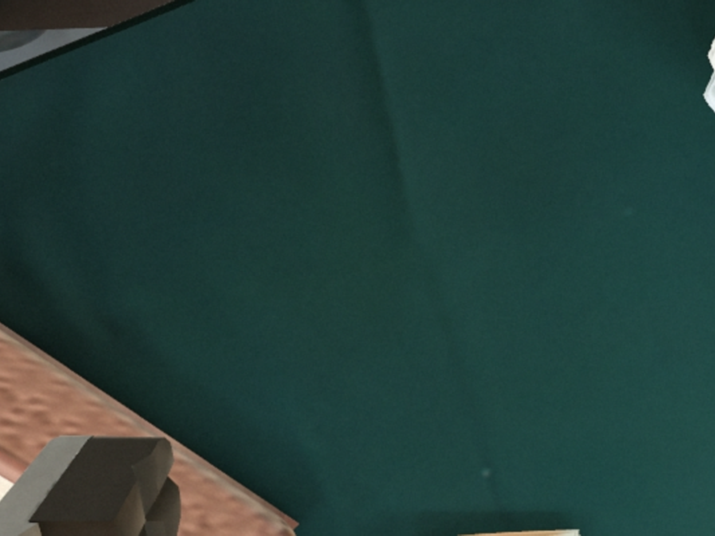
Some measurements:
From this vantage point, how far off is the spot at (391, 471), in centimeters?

Maybe 35.2 cm.

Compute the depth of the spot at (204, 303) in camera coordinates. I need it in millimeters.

It's 313 mm away.

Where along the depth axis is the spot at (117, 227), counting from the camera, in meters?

Close to 0.299 m.

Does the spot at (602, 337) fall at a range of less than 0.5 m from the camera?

yep

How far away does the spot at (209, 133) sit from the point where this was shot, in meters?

About 0.278 m from the camera.

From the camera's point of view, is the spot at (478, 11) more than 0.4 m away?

nope

